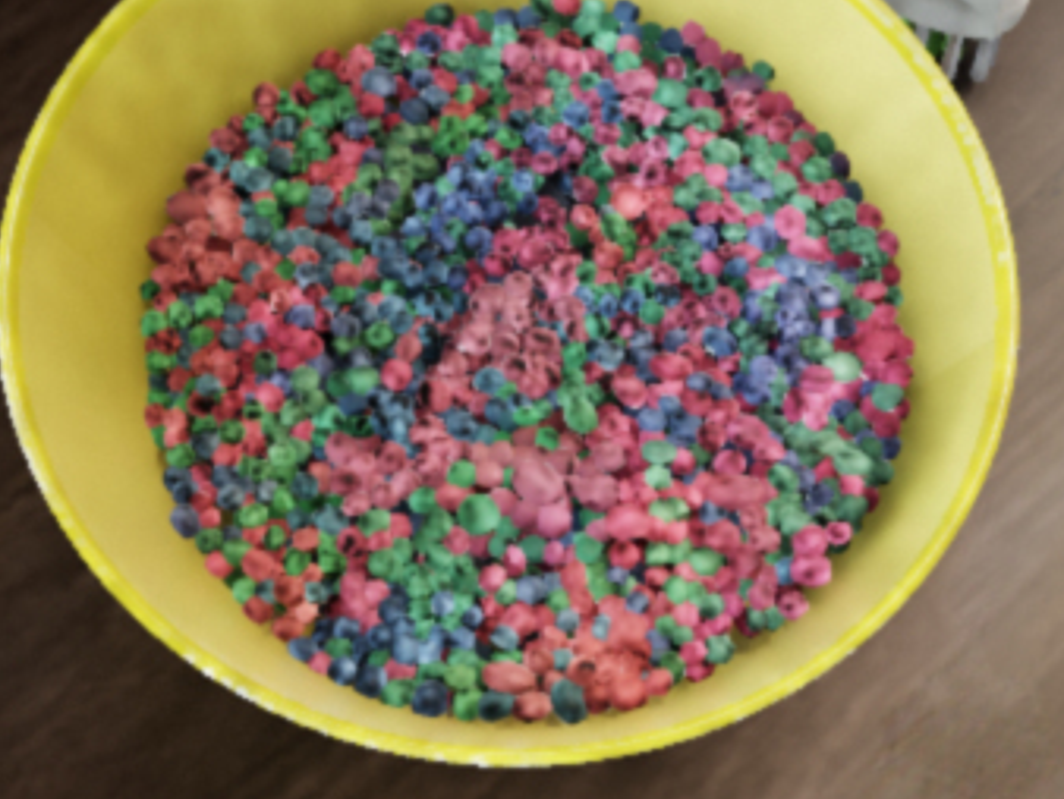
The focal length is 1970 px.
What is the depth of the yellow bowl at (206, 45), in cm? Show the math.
Actual span ≈ 17.1 cm
Edges: (3, 374), (1012, 374)
Span in pixels = 1012 − 3 = 1009 px
Depth = focal length × actual span / span in pixels = 1970 × 17.1 / 1009 = 33.4 cm
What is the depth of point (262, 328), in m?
0.365
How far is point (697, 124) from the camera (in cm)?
37.7
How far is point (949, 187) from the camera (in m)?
0.357
